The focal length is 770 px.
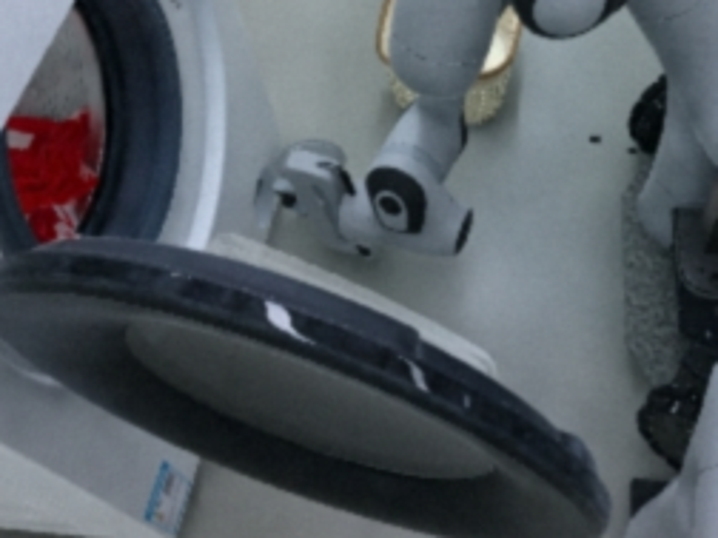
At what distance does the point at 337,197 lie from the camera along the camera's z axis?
3.589 feet

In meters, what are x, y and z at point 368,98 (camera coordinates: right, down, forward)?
(0.029, -0.312, 1.409)

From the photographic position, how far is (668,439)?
947 mm

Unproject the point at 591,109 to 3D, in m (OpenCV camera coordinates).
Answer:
(0.425, -0.290, 1.329)

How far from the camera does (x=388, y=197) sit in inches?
39.25

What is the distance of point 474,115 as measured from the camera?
51.42 inches

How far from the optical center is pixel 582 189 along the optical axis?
1.248m

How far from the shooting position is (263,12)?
61.15 inches

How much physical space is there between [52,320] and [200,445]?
0.272m

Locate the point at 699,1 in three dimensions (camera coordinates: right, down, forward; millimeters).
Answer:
(344, -271, 714)

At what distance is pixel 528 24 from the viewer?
2.246ft

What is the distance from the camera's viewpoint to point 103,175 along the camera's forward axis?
0.975 meters

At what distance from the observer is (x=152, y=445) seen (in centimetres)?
93.8
